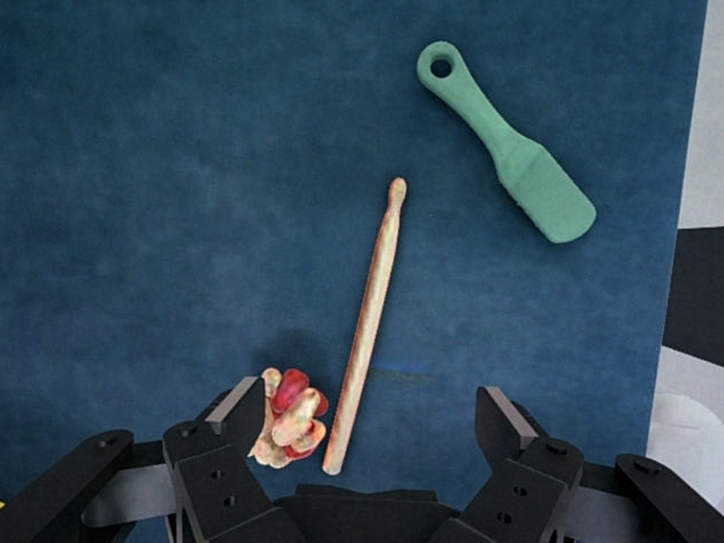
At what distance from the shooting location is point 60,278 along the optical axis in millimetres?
295

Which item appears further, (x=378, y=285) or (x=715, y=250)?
(x=715, y=250)

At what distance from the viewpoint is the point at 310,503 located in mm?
72

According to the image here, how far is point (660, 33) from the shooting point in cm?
25.8

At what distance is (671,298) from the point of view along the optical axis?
0.420 meters

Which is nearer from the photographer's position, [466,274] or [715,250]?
[466,274]

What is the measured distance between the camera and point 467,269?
277 millimetres

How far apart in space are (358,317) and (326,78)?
0.188 meters

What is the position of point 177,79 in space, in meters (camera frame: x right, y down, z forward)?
(-0.147, -0.152, 0.278)

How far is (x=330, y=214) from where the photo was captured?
11.00 inches

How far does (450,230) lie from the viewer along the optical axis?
0.904 ft

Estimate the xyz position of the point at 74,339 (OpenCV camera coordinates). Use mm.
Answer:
(-247, 59, 298)

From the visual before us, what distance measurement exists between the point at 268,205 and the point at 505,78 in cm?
20.5

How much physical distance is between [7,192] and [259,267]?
0.224m

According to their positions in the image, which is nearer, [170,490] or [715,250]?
[170,490]

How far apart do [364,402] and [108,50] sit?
351mm

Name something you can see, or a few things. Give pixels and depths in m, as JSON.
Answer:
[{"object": "wooden drumstick", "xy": [377, 301], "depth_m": 0.268}, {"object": "light green brush", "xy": [532, 186], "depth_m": 0.249}]

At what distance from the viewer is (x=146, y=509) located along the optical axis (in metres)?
0.089
